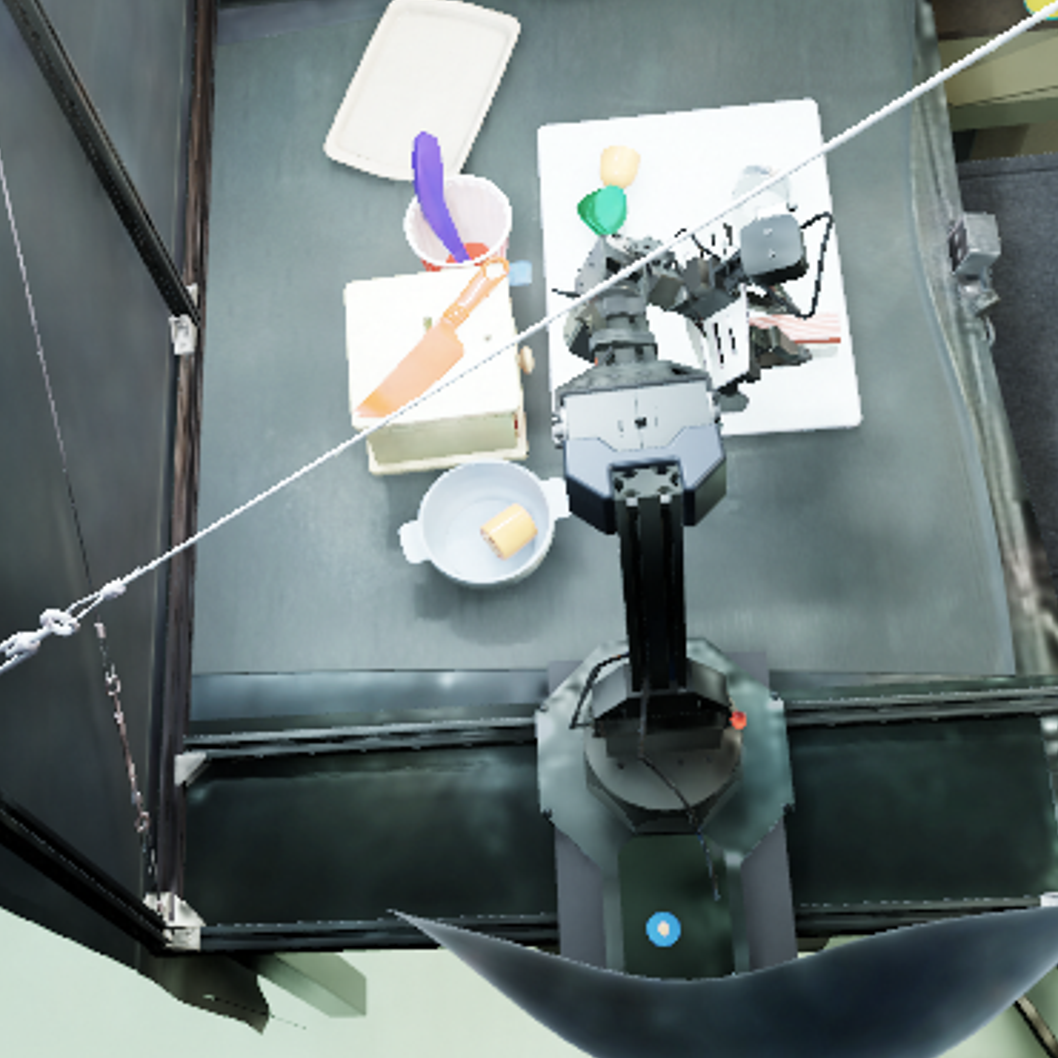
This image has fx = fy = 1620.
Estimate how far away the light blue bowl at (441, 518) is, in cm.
152.3
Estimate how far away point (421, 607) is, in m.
1.477
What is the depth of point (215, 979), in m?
1.679
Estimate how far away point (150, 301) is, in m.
1.540
